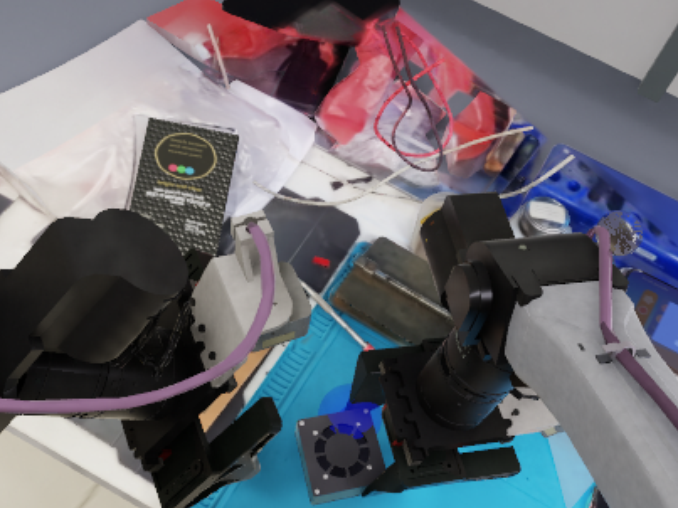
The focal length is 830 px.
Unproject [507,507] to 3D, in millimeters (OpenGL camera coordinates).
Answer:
(148, -223, -739)

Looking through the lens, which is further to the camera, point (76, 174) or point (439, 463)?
point (76, 174)

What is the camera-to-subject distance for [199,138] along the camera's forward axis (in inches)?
33.16

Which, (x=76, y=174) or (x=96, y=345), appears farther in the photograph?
(x=76, y=174)

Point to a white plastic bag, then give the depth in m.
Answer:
[66, 118], 0.862 m

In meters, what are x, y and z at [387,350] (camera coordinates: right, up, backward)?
(0.038, -0.076, -0.656)

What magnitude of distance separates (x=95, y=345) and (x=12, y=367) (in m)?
0.039

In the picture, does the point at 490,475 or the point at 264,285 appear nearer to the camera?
the point at 264,285

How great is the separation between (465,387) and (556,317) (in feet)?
0.474

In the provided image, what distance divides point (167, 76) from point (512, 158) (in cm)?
40.3

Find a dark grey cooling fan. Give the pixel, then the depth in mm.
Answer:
(337,434), 671 mm

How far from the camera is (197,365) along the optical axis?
496 millimetres

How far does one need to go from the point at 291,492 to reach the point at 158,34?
0.567m

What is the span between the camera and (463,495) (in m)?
0.739

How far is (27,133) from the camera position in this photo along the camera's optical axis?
0.856 metres

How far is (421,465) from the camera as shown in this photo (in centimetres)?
60.0

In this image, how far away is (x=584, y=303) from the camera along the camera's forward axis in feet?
1.446

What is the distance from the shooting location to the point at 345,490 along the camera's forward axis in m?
0.648

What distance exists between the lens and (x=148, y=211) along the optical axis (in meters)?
0.811
